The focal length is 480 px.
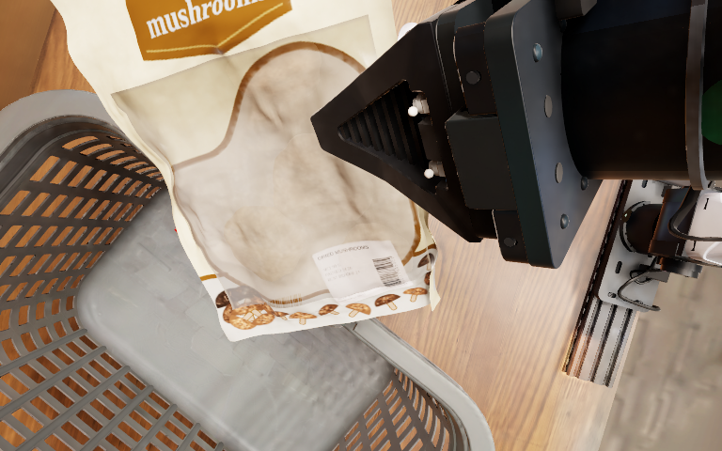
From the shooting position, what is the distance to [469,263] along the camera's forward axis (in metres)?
0.622

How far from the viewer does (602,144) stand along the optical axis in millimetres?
121

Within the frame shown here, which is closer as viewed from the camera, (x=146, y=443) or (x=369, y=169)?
(x=369, y=169)

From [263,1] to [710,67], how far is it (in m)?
0.136

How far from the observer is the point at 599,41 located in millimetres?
113

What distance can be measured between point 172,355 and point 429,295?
440 millimetres

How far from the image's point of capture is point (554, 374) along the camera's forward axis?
63.1cm

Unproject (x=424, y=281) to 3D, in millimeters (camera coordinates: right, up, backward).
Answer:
(33, -29, -250)

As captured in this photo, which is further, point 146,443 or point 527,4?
point 146,443

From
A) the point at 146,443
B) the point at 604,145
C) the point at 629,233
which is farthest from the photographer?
the point at 629,233

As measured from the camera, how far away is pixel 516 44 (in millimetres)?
97

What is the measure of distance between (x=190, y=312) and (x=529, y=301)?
0.428m

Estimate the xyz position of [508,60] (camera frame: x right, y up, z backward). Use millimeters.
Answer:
(30, 34, -99)

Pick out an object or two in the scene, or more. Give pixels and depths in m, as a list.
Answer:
- grey plastic basket (247,409): 0.592 m

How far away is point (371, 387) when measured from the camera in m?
0.594

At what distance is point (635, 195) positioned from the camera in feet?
1.939

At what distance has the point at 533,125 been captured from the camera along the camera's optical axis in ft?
0.350

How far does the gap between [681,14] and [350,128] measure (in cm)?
10.7
